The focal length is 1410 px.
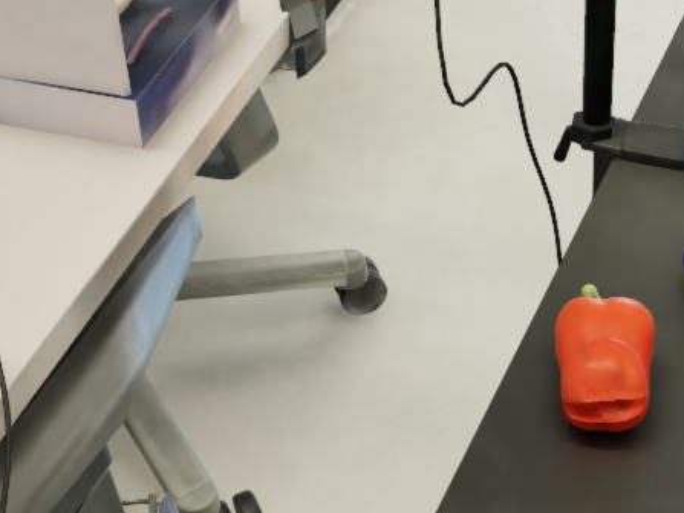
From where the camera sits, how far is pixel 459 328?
1732 mm

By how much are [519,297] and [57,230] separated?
1.171 metres

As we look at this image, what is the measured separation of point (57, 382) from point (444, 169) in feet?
4.544

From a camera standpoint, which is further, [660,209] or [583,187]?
[583,187]

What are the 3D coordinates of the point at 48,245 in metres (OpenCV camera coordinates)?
(-0.132, -0.005, 0.638)

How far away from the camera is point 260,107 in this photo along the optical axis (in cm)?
128.7

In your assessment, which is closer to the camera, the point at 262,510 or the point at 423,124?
the point at 262,510

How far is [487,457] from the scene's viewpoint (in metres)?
0.665

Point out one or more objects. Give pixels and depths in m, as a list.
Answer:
- red bell pepper (622,354): 0.648 m

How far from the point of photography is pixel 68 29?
2.135ft

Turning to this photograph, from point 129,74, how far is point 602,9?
0.852 ft

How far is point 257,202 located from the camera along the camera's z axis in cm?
195.3

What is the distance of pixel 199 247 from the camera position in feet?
6.221

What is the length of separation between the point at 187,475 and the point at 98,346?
852 millimetres

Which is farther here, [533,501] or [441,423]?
[441,423]

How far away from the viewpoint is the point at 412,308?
1.767 metres

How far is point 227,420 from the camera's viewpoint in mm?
1660

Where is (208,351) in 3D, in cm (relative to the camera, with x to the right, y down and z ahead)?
(-16.4, 11.7, 174.8)
